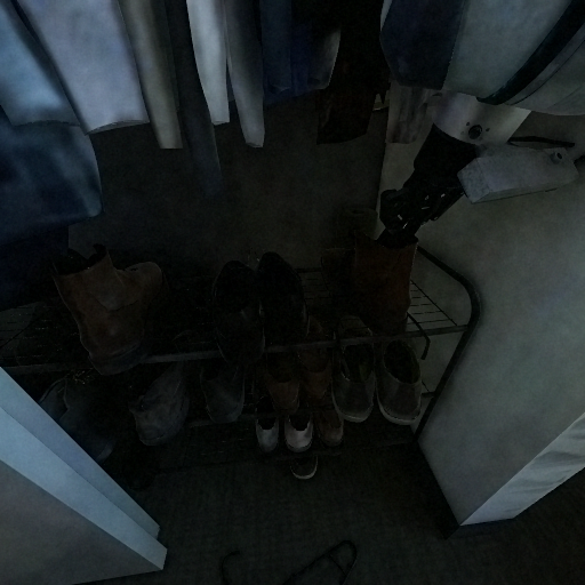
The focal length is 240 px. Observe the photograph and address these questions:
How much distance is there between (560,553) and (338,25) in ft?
3.663

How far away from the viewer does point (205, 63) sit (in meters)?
0.225

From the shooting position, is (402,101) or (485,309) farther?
(485,309)

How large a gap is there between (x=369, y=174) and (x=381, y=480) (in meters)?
0.931

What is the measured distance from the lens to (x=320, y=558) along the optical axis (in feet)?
1.883

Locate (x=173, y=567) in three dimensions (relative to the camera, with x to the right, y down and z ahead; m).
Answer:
(-0.280, 0.644, 0.572)

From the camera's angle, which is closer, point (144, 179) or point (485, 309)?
point (485, 309)

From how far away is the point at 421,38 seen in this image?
0.497 ft

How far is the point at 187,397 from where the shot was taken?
0.557m

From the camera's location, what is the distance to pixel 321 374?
52.5 centimetres

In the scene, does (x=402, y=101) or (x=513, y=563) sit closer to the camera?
(x=402, y=101)

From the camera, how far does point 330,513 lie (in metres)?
0.646

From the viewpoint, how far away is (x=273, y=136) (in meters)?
0.705

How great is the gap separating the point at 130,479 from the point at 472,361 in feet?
2.628

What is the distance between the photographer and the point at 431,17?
143 millimetres

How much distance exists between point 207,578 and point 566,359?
82.4 cm

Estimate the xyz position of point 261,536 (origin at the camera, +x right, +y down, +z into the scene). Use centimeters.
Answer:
(-7.9, 61.2, 61.2)

